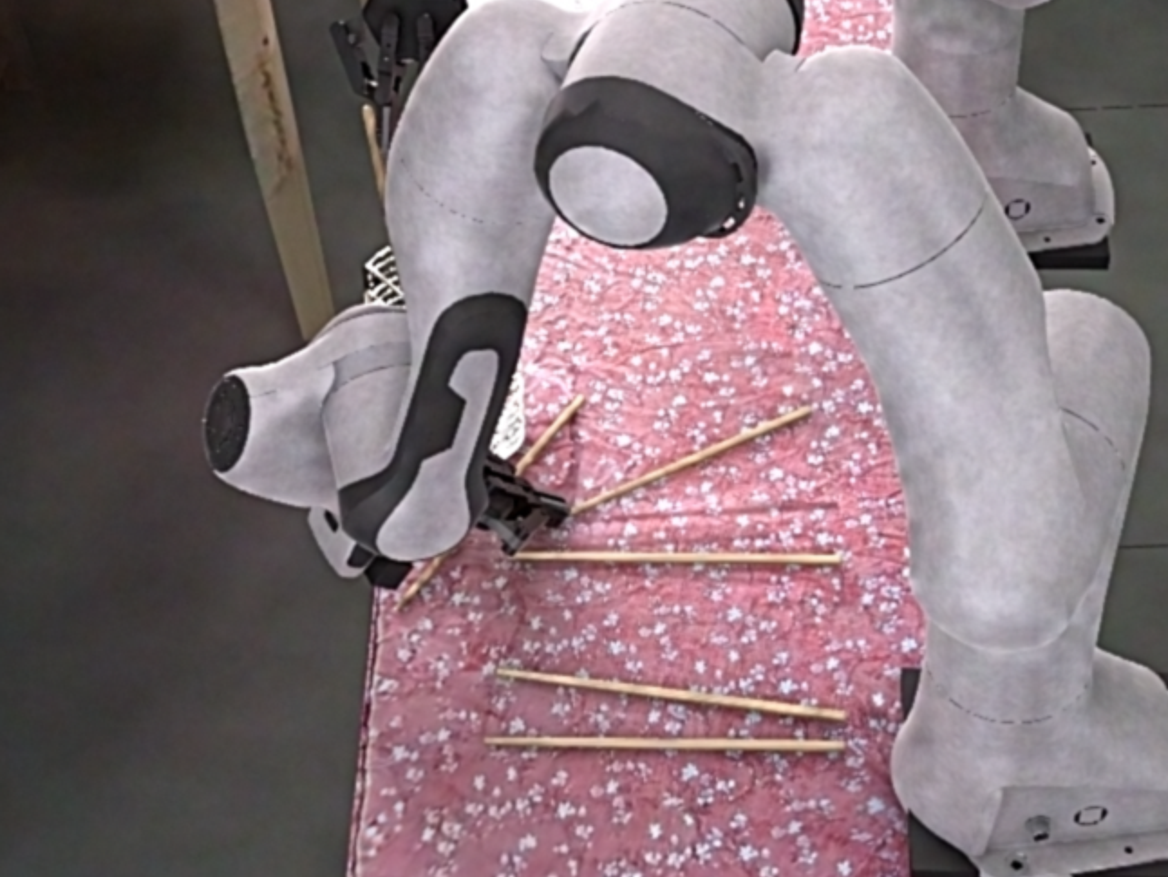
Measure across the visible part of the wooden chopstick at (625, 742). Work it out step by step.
Actual span ≈ 26.6 cm
Edge pixels: (484, 741), (846, 746)
Span in pixels = √((846 - 484)² + (746 - 741)²) = 362 px
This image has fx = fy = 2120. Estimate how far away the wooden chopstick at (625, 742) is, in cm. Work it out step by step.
Depth = focal length × actual span / span in pixels = 2120 × 26.6 / 362 = 155.8 cm
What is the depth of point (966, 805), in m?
1.44
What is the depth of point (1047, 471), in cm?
119.1
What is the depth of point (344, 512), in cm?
141.1
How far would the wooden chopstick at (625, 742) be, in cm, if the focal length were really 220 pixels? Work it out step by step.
Depth = focal length × actual span / span in pixels = 220 × 26.6 / 362 = 16.2 cm
